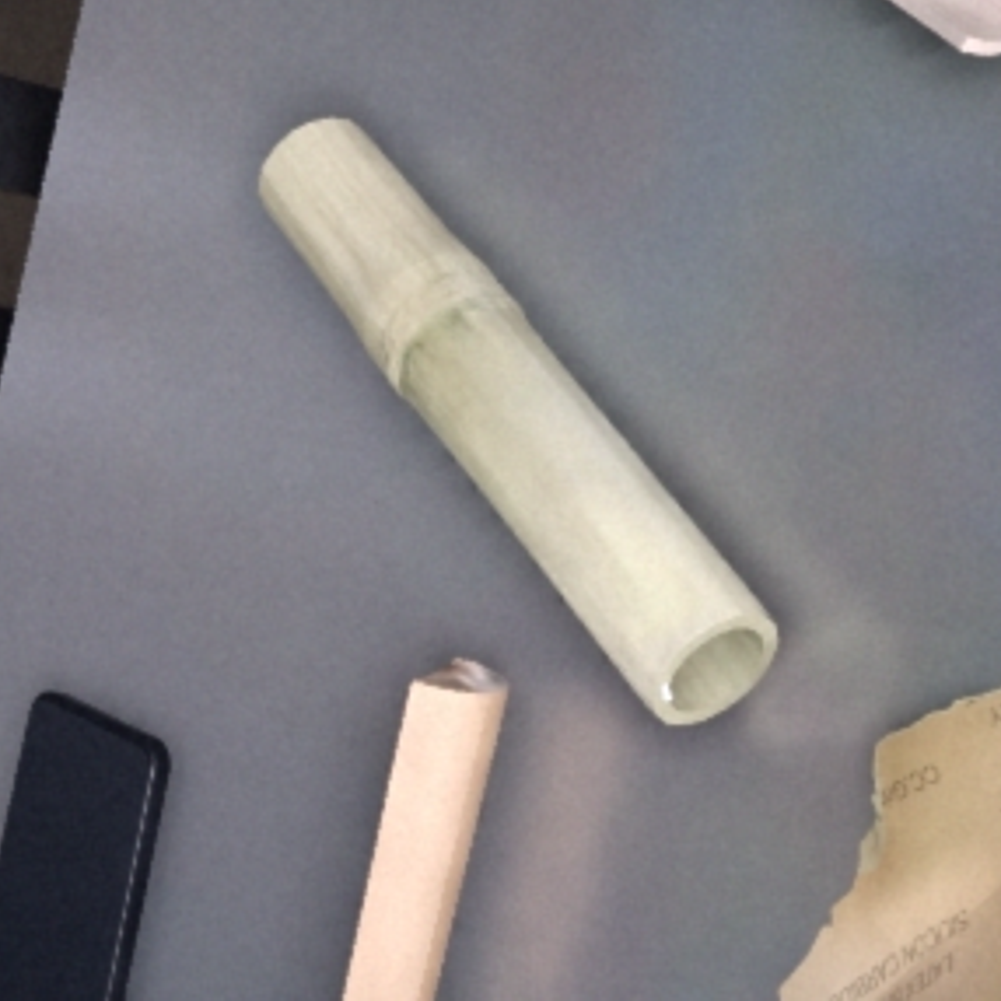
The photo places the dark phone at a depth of 37.3 inches.
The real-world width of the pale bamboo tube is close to 1.6 inches.
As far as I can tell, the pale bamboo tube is 29.8 inches from the camera.
